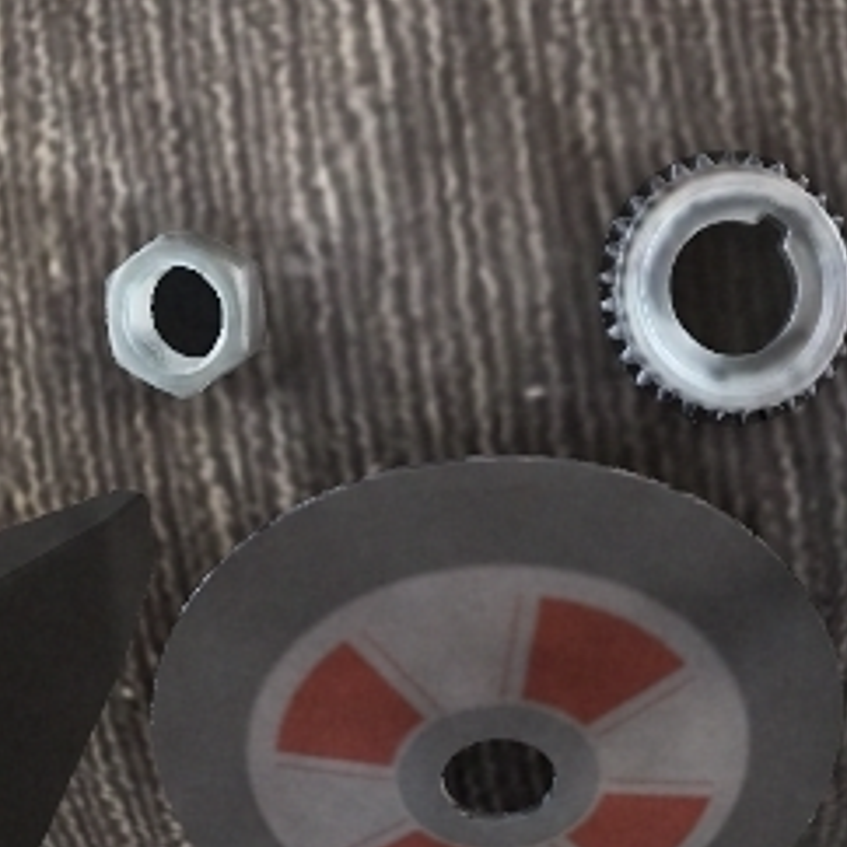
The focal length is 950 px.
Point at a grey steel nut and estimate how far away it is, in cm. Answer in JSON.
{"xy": [190, 306], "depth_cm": 12.4}
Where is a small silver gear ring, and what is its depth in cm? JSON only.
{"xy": [754, 281], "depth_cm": 11.5}
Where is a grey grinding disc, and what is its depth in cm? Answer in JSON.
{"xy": [551, 607], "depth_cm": 11.4}
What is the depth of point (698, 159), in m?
0.114
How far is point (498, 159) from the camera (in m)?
0.117
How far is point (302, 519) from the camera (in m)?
0.112
